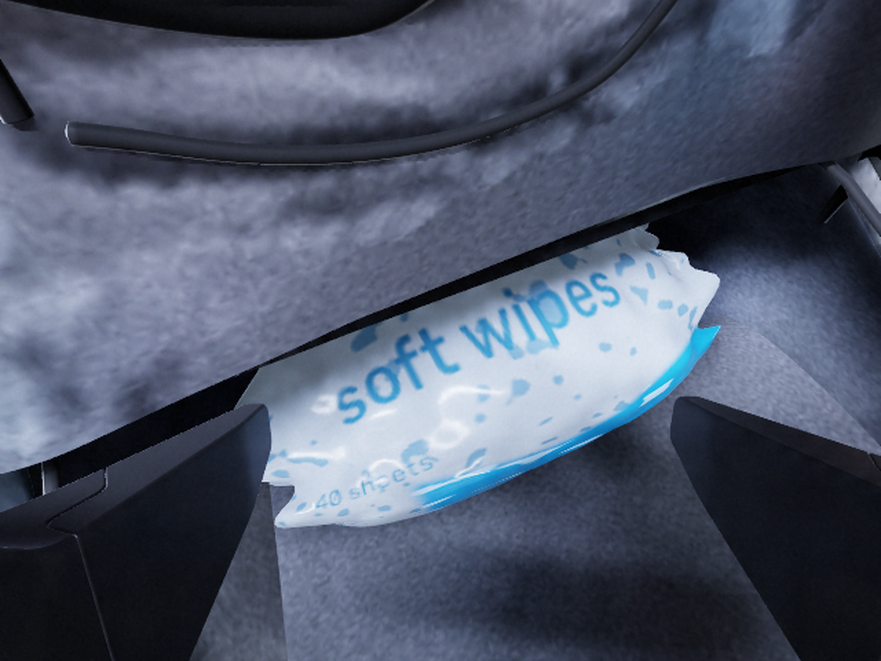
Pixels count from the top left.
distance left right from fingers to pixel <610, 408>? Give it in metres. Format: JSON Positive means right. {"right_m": 0.063}
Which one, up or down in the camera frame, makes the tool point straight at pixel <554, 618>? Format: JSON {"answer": "down"}
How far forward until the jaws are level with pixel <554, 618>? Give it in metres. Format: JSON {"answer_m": 0.038}
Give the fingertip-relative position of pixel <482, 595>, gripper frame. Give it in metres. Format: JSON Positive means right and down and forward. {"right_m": 0.010, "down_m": 0.097, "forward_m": 0.047}
